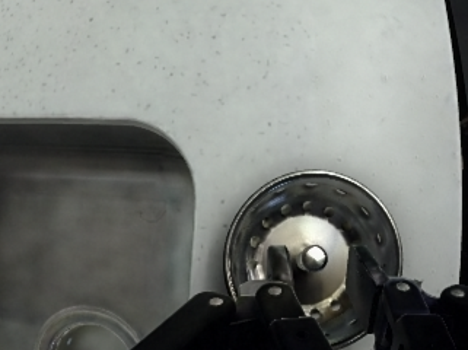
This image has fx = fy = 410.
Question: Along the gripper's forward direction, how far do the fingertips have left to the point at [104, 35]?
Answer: 84 mm

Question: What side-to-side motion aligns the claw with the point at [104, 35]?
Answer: left by 113 mm

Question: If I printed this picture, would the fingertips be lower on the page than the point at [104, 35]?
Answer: yes

